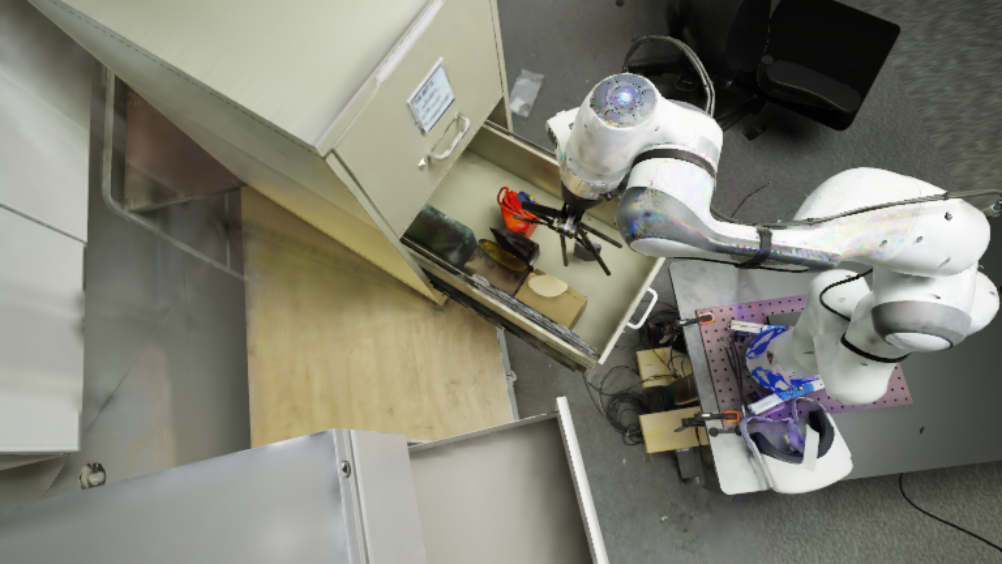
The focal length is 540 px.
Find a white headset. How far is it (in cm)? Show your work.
Position in the image: (795, 470)
Opposite edges: (758, 466), (836, 426)
Size in the image = √((836 − 758)² + (466 − 426)²) = 88 px
Physical size ≈ 20.5 cm
Depth = focal length × physical size / size in the image = 540 × 20.5 / 88 = 125.8 cm
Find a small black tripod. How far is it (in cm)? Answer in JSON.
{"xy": [583, 235], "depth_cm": 95.6}
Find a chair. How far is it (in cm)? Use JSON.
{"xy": [823, 54], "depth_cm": 197.3}
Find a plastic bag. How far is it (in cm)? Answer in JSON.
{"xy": [534, 81], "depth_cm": 261.2}
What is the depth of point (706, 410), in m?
1.362
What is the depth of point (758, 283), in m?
1.443
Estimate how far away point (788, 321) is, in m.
1.368
